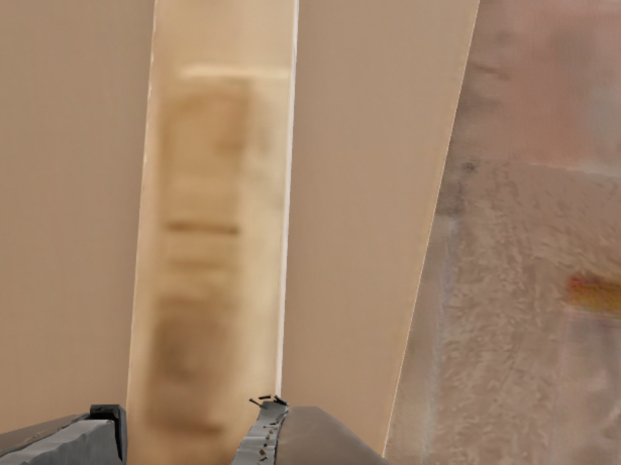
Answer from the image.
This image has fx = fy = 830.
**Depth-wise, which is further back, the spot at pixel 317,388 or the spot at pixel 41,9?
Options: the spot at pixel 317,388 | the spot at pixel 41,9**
the spot at pixel 41,9

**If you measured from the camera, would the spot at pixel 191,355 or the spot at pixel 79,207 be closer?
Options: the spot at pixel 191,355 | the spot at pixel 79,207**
the spot at pixel 191,355

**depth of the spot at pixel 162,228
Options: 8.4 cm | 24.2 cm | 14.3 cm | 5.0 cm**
8.4 cm

